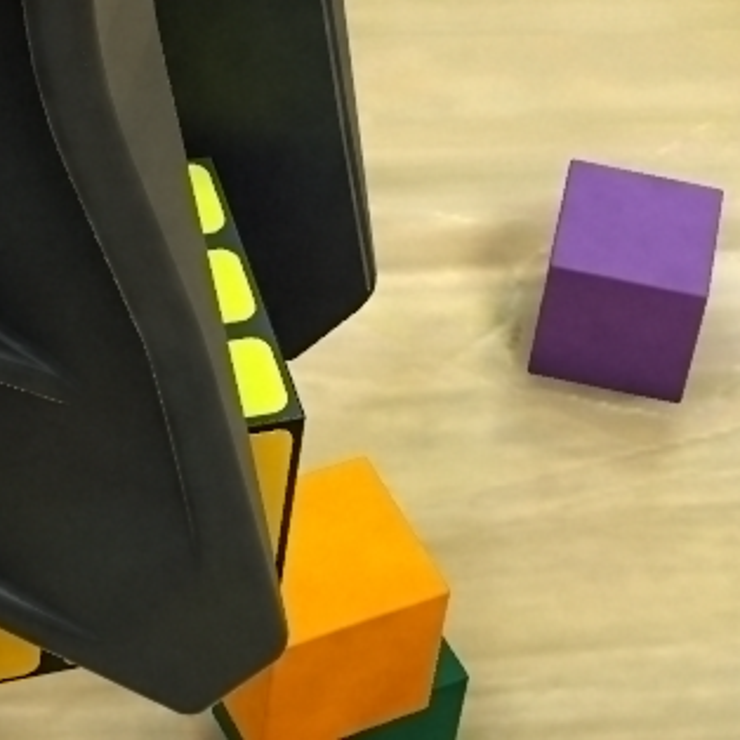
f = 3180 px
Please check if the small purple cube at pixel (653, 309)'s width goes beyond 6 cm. no
